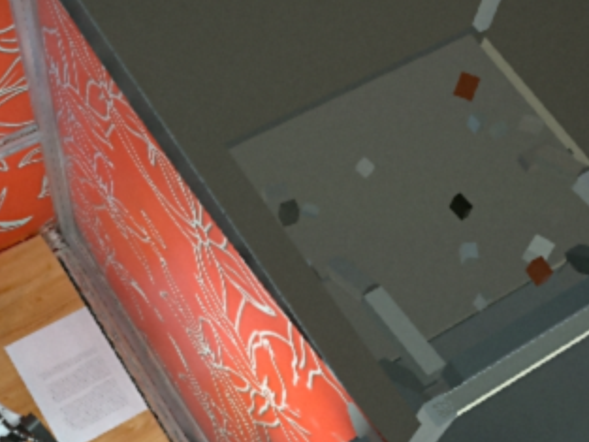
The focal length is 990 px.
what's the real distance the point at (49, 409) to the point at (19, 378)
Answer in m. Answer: 0.10
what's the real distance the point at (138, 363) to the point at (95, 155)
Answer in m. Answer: 0.61
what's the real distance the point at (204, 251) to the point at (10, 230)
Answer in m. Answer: 0.99
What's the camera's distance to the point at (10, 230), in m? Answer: 2.37
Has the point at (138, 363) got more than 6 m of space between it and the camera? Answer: Nope.
